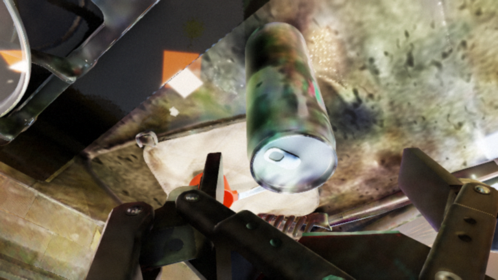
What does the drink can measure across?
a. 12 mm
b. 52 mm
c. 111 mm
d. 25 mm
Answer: b
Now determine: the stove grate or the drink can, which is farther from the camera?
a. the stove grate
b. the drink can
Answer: a
